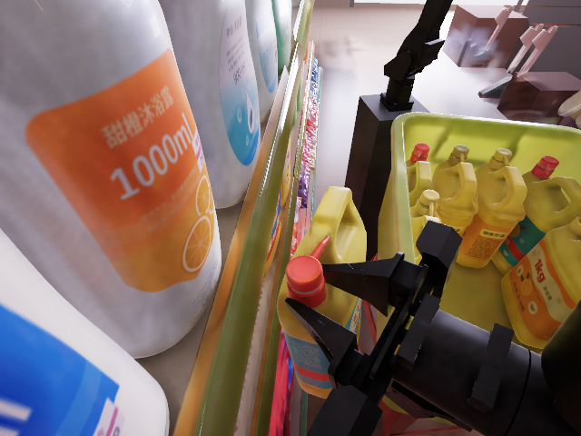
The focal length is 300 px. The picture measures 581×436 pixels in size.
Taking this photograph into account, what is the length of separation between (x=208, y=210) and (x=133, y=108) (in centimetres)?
6.8

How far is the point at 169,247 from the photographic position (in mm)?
128

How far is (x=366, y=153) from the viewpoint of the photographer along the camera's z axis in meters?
0.82

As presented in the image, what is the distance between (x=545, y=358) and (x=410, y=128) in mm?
551

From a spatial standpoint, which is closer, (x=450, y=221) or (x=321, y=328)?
(x=321, y=328)

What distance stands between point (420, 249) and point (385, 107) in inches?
24.73

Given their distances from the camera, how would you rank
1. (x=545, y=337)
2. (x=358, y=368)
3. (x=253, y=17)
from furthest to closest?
(x=545, y=337)
(x=253, y=17)
(x=358, y=368)

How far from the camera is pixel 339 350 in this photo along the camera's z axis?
19.1 centimetres

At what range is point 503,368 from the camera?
0.17 metres

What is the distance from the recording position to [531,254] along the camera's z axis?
1.810 feet

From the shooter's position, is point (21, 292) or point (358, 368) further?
point (358, 368)

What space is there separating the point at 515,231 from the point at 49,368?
0.74m

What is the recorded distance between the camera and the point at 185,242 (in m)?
0.14

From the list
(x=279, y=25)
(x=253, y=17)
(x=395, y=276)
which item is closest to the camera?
(x=395, y=276)

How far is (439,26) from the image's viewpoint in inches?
24.54

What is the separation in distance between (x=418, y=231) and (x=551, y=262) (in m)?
0.23

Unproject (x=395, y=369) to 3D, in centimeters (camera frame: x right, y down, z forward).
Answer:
(6.7, 9.6, 19.4)

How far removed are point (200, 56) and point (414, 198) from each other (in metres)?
0.47

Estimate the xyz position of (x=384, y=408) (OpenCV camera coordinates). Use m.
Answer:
(0.206, 0.416, 0.666)

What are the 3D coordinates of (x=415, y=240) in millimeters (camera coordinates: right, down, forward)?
(197, 35, 481)

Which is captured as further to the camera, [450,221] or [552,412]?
[450,221]

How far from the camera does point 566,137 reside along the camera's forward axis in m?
0.58

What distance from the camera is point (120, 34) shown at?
87mm
